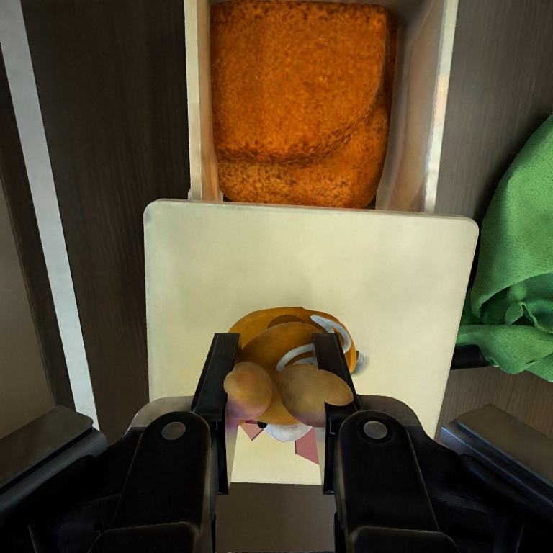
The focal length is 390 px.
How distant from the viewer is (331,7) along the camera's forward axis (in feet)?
0.622

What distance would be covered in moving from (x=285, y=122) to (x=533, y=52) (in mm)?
178

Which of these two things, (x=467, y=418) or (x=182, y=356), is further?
(x=182, y=356)

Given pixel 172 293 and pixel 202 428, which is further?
pixel 172 293

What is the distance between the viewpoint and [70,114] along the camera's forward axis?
0.257 m

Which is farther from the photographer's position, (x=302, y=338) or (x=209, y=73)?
(x=209, y=73)

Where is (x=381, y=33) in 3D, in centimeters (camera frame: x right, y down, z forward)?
(5.2, -12.0, 19.3)

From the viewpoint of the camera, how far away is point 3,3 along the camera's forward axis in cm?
83.4

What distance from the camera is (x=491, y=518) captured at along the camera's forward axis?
0.060 m

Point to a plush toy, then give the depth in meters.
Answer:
[276,369], 0.104 meters

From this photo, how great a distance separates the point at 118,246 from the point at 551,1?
323 millimetres

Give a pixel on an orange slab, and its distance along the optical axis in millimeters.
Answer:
[328,150], 217 millimeters

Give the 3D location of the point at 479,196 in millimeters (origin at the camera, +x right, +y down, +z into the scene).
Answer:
(145, -57, 278)

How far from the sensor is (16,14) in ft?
2.756

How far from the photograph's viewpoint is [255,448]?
207mm

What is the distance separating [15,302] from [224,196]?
138 mm

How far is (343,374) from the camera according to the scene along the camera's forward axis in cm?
8.9

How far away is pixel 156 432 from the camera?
6.8 cm

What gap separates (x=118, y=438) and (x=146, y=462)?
1.061 feet
